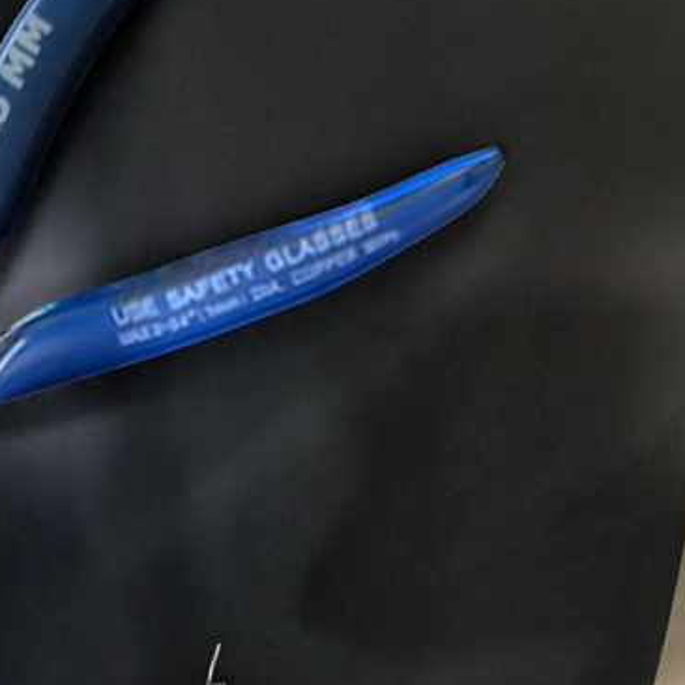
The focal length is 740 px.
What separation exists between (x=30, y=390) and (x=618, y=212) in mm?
109

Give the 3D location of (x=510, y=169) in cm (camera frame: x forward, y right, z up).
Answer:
(12.6, 3.0, 3.0)

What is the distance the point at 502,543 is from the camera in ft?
0.471

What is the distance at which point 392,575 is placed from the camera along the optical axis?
0.142 m

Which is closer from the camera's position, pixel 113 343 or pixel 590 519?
pixel 113 343

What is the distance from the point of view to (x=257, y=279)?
0.374ft

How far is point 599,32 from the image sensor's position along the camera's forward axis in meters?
0.122

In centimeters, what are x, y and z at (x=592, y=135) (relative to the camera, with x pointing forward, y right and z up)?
(12.7, 4.7, 3.7)

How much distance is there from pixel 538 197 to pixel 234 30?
61 mm

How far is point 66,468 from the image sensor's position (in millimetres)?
128

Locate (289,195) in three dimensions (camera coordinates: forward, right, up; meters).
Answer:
(0.122, -0.009, 0.025)

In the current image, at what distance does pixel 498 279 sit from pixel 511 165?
0.020 meters

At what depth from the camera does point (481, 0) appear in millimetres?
118

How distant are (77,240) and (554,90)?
8.8cm

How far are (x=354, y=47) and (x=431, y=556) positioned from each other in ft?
0.316

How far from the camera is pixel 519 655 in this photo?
0.497 ft

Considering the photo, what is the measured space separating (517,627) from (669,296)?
0.247 ft

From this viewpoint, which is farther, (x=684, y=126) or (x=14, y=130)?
(x=684, y=126)

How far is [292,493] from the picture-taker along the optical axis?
0.135m

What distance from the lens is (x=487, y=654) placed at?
15.0 centimetres
